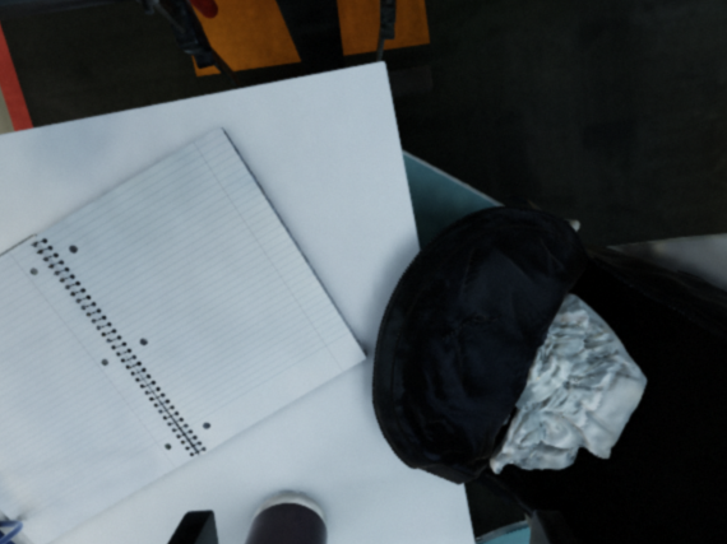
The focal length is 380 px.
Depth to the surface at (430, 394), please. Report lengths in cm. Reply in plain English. In camera coordinates, the surface at (430, 394) has a depth of 35.3 cm.
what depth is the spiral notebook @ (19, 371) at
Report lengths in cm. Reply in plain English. Measured from the camera, the spiral notebook @ (19, 371) is 39.4 cm away.
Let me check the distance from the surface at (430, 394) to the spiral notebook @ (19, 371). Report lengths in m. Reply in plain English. Measured point to point, the surface at (430, 394) and the spiral notebook @ (19, 371) are 0.407 m apart.
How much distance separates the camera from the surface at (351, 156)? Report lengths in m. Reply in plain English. The distance between the lens and the surface at (351, 156) is 0.366 m.
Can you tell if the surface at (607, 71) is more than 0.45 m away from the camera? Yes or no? yes
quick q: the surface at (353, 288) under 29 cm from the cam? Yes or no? no
